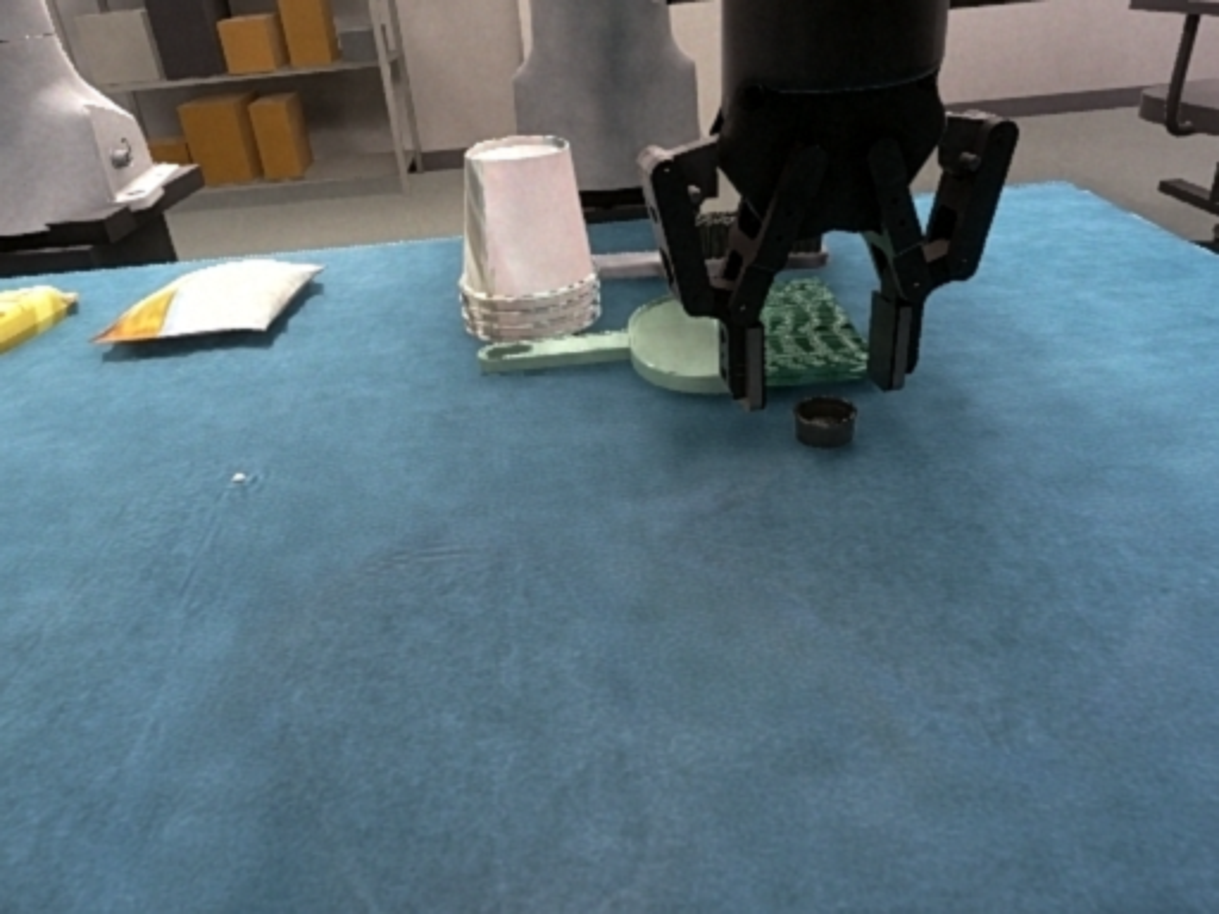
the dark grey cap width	2.5 centimetres.
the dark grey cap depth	37.6 centimetres.
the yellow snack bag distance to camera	59.1 centimetres.
